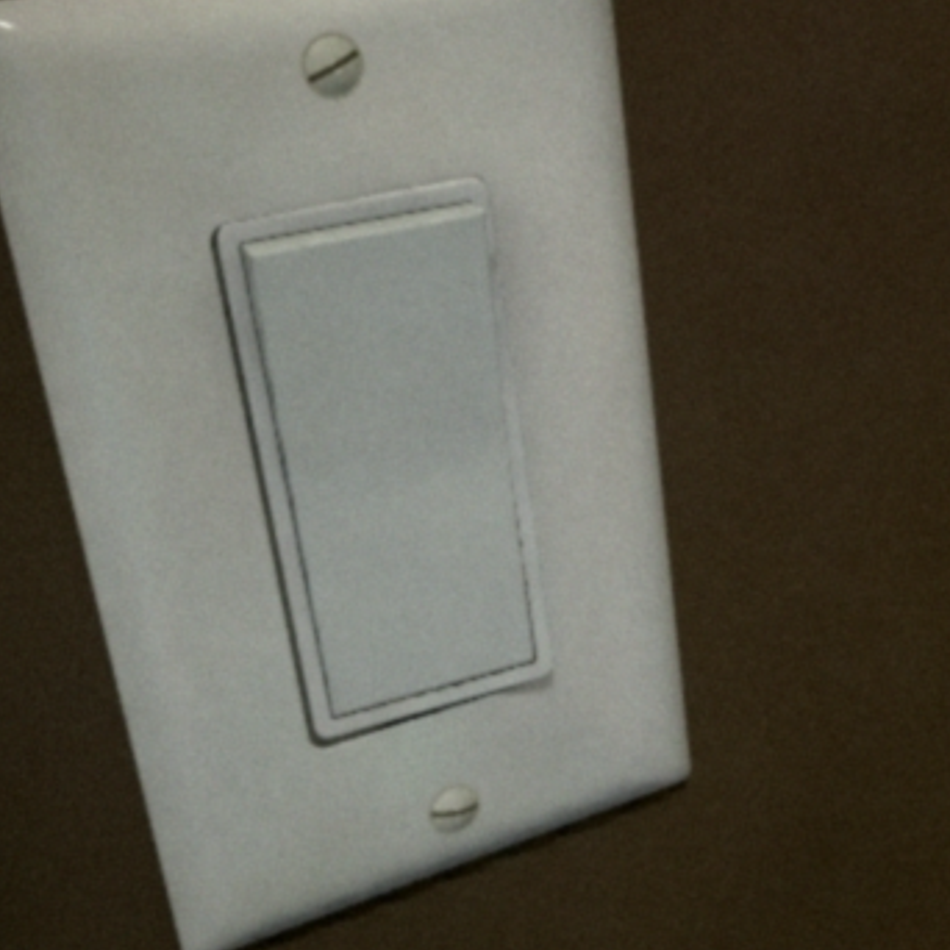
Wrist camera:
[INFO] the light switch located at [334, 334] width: 27 mm
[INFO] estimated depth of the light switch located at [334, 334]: 182 mm
